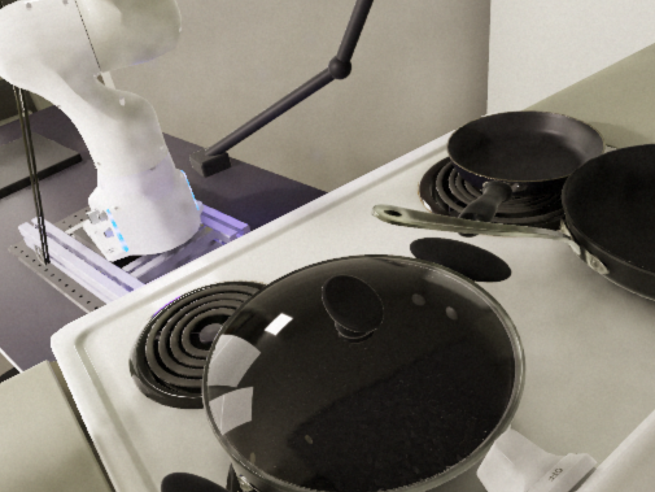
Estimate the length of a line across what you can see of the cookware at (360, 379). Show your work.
True span: about 22.5 cm
Opposite edges: (202, 379), (525, 379)
Span in the image = 525 - 202 = 323 px
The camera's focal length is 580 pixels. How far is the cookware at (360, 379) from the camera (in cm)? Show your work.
Distance from the camera = focal length * true span / span in the image = 580 * 22.5 / 323 = 40.4 cm
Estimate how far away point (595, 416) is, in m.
0.502
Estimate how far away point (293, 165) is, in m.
2.207
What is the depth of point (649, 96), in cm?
94.9
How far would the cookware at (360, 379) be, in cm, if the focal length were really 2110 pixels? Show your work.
Distance from the camera = focal length * true span / span in the image = 2110 * 22.5 / 323 = 147.0 cm
